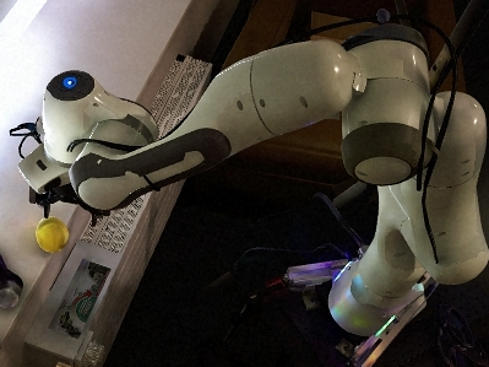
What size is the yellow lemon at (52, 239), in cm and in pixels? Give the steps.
True size ≈ 7.4 cm
Endpoints: (52, 217), (52, 252)
Size in the image = 252 − 217 = 35 px
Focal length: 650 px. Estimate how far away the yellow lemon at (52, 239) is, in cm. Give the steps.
Distance from the camera = focal length × true size / size in the image = 650 × 7.4 / 35 = 137.4 cm
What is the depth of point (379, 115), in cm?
79.2
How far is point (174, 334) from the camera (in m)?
2.189
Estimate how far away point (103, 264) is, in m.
1.583
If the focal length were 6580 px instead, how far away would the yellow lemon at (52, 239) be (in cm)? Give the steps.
Distance from the camera = focal length × true size / size in the image = 6580 × 7.4 / 35 = 1391.2 cm
